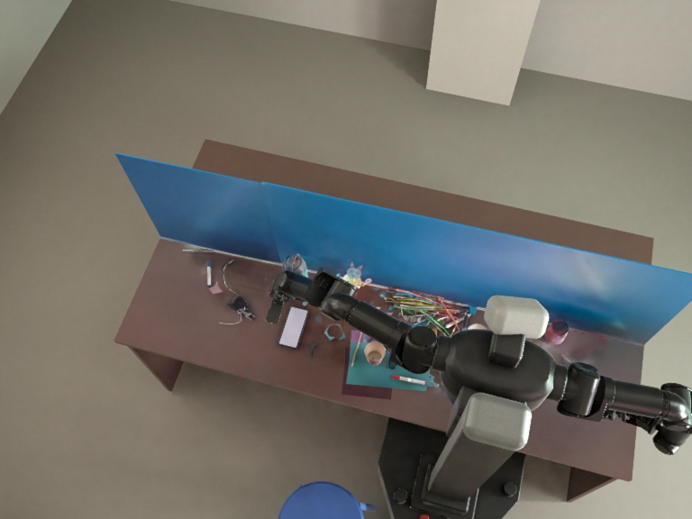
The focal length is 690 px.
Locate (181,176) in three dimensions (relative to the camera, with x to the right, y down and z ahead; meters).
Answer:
(-0.551, -0.279, 2.300)

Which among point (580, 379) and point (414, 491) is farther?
point (414, 491)

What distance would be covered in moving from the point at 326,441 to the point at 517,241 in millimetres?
1488

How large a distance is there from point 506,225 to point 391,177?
3.678ft

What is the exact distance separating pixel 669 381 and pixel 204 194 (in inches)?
91.72

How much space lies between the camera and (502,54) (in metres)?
3.66

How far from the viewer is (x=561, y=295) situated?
7.755ft

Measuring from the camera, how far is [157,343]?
8.492 ft

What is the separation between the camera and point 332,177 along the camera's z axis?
2.91m

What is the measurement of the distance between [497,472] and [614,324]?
2.589ft

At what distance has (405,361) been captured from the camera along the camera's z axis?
6.539ft

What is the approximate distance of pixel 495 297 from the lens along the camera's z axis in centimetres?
186.7

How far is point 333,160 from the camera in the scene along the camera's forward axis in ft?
12.59

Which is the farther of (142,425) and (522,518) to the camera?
(142,425)

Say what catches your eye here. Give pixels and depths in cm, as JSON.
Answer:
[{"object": "teal paper sheet", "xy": [362, 377], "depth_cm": 251.0}, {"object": "pinkish red container", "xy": [557, 334], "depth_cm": 248.4}, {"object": "phone", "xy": [291, 339], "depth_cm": 257.4}]

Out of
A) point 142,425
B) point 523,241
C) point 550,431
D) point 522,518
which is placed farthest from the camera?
point 142,425

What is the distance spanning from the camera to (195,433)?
10.405 feet

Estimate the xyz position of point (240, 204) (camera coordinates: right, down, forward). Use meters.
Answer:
(-0.366, -0.189, 2.377)
